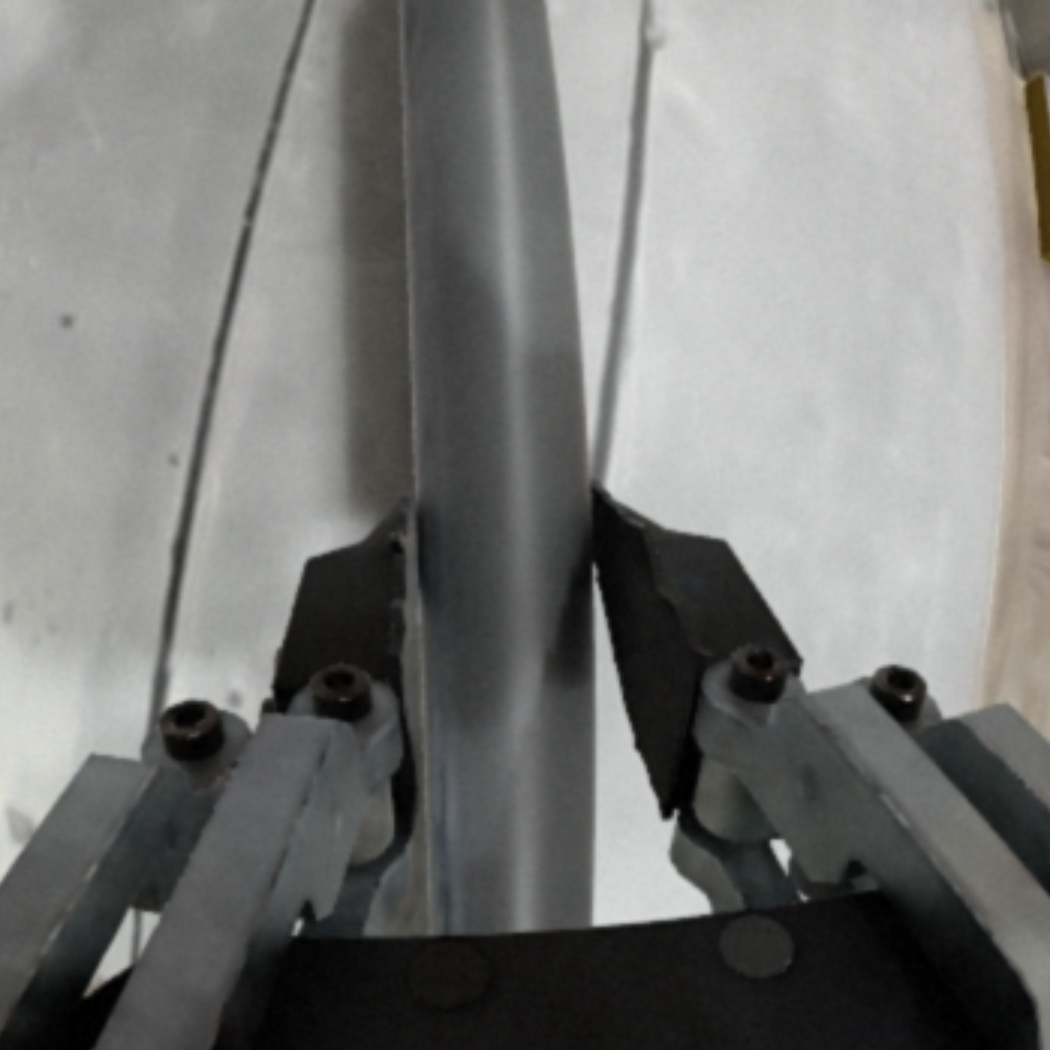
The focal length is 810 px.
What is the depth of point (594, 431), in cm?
17.1
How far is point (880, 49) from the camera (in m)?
0.174
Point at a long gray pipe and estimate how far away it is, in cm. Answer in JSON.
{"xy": [515, 738], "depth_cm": 11.0}
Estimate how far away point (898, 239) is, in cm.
17.5
